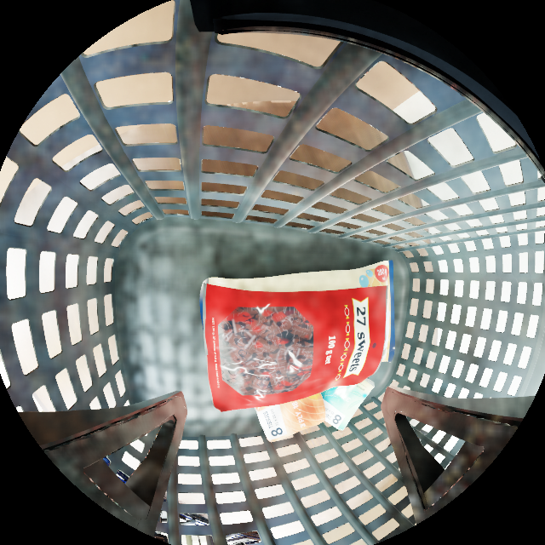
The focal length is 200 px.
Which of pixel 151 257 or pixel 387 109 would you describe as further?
pixel 151 257

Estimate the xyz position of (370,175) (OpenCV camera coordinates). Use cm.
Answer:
(15.7, -15.4, 26.7)

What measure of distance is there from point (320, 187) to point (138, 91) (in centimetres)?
21.1

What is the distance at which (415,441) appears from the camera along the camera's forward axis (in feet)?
0.152

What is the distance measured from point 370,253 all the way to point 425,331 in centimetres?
29.2

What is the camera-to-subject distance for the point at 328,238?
0.669ft

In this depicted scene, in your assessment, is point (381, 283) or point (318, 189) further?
point (381, 283)

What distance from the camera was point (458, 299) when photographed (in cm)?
17.3

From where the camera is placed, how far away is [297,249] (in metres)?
0.201

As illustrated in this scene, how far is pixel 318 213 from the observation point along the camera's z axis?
13.9cm

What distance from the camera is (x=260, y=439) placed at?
229mm

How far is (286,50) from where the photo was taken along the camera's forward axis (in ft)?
0.389

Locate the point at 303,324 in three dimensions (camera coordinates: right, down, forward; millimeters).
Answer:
(24, 39, 149)

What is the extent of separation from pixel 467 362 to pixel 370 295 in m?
0.181

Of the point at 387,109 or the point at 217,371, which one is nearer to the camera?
the point at 387,109

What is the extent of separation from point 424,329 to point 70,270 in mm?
614

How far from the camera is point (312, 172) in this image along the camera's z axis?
0.086 metres
